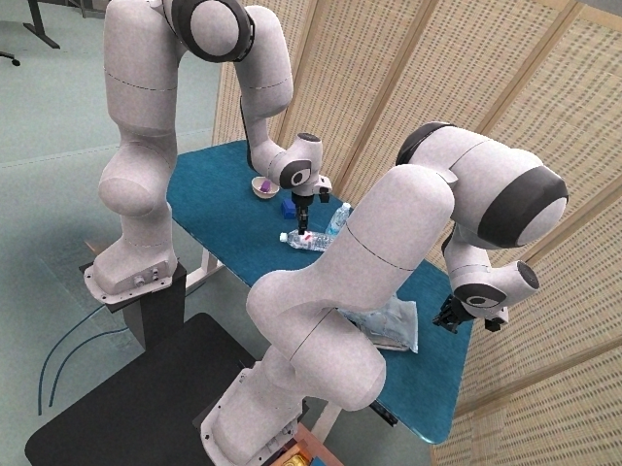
Report the depth value at pixel 270,424. (in m) Digits only.
0.552

Is pixel 141,147 nearer than 0.24 m to the camera or not?
No.

Pixel 273,65 is how far from the camera? (in m) Digits only.
0.521

Please give distance of pixel 270,424 from pixel 380,282. (in m) Digits only.
0.413

camera to pixel 137,409 distance pls
(in m) Digits only.
1.058

